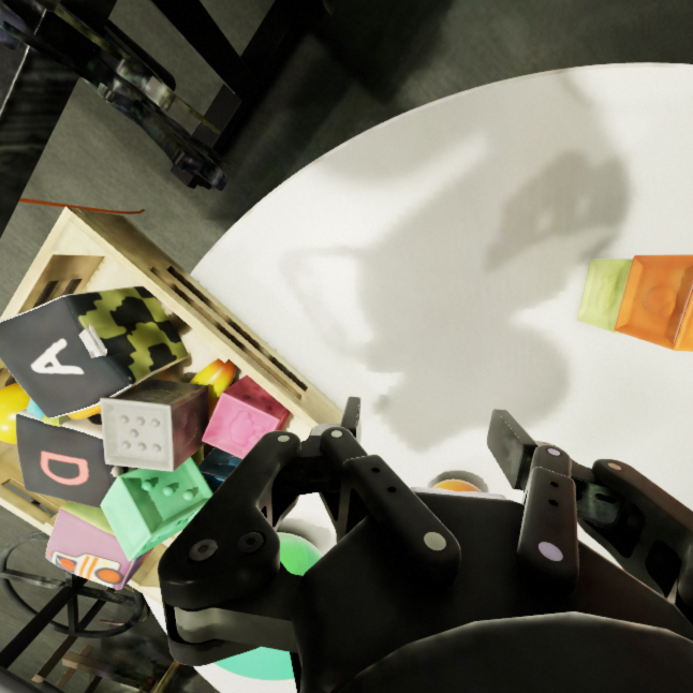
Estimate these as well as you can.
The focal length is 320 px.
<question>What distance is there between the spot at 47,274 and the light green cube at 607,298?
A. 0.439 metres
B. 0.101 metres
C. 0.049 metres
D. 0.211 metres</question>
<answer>A</answer>
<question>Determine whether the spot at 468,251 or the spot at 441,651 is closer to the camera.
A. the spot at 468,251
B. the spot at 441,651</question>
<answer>B</answer>
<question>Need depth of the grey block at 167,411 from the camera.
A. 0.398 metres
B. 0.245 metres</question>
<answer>B</answer>
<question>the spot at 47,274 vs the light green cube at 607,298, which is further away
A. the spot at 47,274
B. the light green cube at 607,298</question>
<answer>A</answer>
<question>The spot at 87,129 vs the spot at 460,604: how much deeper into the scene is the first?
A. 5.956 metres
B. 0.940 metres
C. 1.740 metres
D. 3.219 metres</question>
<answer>B</answer>
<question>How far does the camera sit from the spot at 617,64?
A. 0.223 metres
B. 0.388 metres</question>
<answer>A</answer>
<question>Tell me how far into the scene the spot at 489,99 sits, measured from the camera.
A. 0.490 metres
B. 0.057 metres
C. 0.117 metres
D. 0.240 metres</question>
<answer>D</answer>
